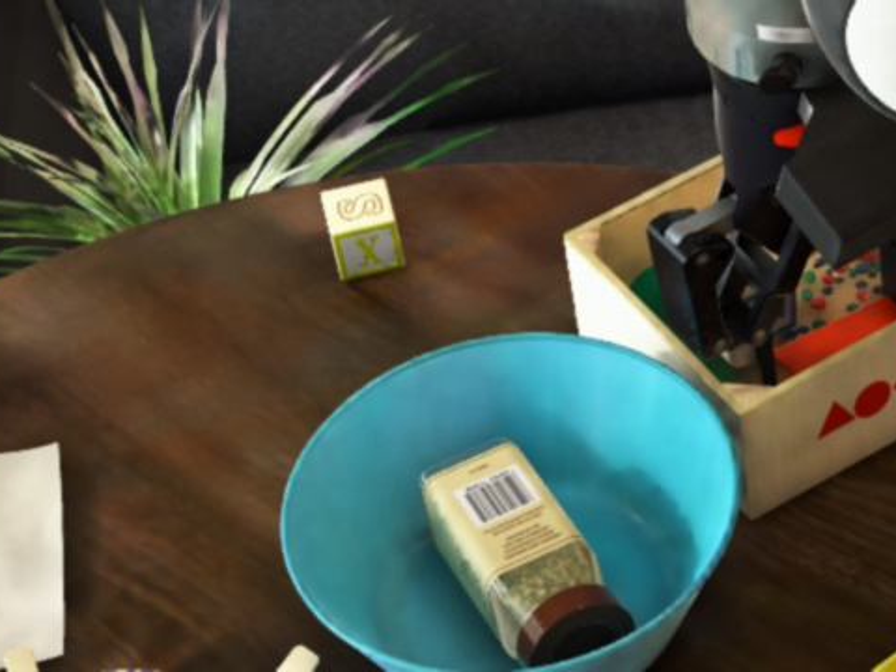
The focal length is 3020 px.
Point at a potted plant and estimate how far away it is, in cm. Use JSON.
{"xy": [154, 187], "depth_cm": 202.2}
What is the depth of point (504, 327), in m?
1.316
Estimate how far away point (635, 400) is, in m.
1.204
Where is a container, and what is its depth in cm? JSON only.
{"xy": [510, 572], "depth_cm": 114.7}
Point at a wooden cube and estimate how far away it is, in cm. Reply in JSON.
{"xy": [364, 232], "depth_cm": 133.1}
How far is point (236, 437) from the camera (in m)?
1.290
